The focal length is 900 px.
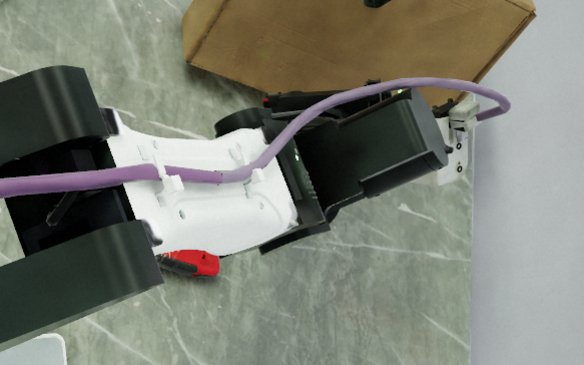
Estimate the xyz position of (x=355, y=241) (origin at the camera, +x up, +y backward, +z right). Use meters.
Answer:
(-0.057, -0.868, 0.061)

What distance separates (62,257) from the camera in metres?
0.324

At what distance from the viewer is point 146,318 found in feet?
2.387

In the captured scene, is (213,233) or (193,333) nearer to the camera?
(213,233)

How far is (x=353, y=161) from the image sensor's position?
0.570 m

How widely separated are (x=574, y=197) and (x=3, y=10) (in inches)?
21.47

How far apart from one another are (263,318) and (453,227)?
26.0 centimetres

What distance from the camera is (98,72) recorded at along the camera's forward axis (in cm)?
77.3

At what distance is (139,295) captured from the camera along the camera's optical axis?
0.731 meters

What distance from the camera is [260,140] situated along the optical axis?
0.507m

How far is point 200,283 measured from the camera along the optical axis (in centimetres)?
76.4

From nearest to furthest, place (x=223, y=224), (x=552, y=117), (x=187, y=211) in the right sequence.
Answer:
(x=187, y=211), (x=223, y=224), (x=552, y=117)

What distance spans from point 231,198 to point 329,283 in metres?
0.406

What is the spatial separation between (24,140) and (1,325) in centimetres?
6.7

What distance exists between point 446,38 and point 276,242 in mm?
356

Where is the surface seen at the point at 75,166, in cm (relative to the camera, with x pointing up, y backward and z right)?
(0.6, -33.4, -8.0)

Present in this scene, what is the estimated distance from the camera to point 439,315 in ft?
2.941

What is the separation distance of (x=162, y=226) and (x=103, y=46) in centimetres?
45.3

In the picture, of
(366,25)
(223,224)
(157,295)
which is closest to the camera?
(223,224)

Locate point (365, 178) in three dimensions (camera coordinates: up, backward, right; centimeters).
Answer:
(0.2, -57.8, 4.7)

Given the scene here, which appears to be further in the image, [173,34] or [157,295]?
[173,34]

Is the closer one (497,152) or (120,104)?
(120,104)

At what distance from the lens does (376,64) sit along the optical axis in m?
0.826
